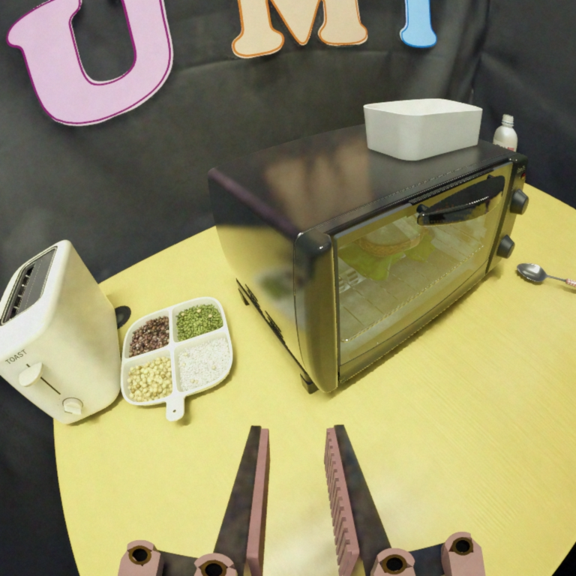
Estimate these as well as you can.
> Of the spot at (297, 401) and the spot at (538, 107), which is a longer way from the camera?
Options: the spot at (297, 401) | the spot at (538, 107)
the spot at (538, 107)
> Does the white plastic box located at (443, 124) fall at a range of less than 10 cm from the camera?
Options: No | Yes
No
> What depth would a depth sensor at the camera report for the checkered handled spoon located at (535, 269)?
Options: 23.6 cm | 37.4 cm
37.4 cm
